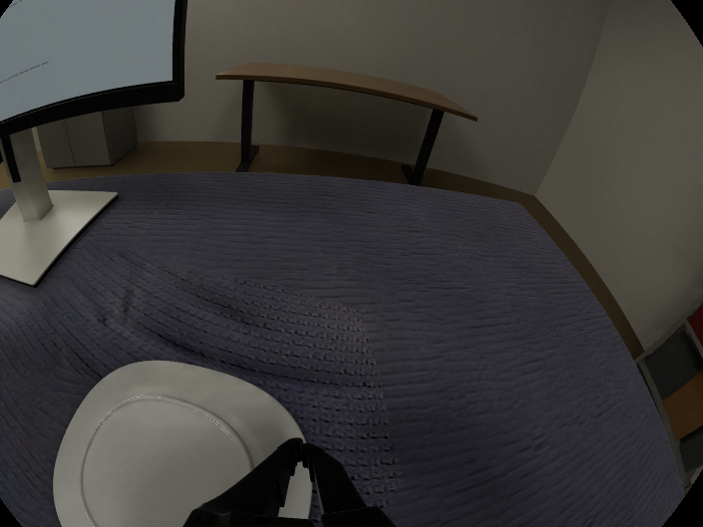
Does point (465, 243) or point (290, 338) sit farther from the camera?
Answer:
Point (465, 243)
What depth does the camera see point (456, 358) at in cm?
Answer:
25.5 centimetres
I'd like the distance from the camera to point (111, 184). Answer in cm.
Answer:
34.5 centimetres
For this image, determine the depth of point (483, 314). Answer in cm.
Answer:
30.4 centimetres
Range to point (548, 318) in cm?
Answer:
32.0 centimetres
How much is the distance from point (111, 184) to point (290, 338) in cm?
Answer:
40.7 centimetres
If I'm looking through this camera, how far away is point (298, 279) in cm?
Answer:
29.0 centimetres
